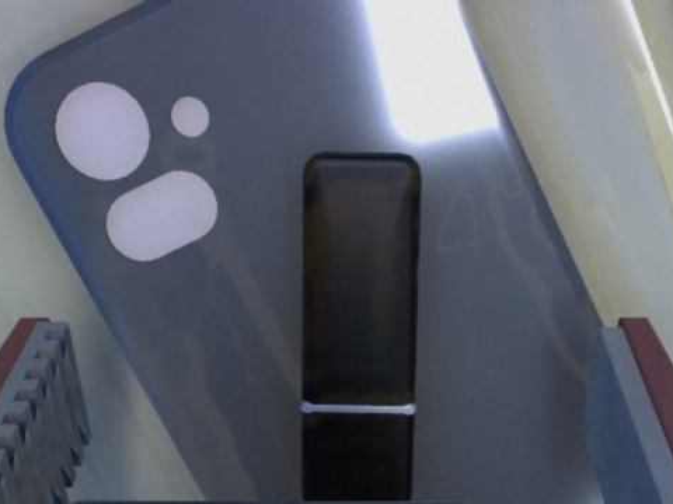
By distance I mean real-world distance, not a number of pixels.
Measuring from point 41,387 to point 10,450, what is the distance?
0.39 inches

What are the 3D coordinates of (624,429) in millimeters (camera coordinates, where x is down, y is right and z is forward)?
(21, 34, 108)

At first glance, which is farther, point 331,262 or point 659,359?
point 331,262

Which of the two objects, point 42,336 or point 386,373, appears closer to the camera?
point 42,336

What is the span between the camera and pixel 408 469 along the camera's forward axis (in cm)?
14.7

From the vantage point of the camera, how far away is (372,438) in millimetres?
146

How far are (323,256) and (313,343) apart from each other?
0.014 metres

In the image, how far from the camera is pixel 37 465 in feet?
0.366

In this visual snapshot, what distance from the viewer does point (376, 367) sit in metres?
0.144

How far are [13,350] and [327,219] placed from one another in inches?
1.90

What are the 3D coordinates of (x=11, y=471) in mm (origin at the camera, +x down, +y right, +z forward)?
(25, -37, 106)

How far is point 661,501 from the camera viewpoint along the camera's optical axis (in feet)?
0.309

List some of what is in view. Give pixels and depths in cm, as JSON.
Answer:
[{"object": "black usb stick", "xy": [369, 366], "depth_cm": 14.4}]

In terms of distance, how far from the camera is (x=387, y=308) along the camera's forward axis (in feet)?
0.466

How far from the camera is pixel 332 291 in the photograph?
14.2 centimetres

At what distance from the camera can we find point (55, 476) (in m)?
0.118
